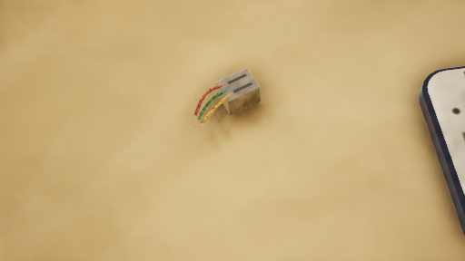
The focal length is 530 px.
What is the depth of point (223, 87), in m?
0.204
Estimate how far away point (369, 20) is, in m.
0.229
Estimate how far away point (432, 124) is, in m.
0.192
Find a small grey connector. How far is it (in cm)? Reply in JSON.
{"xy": [230, 89], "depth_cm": 20.3}
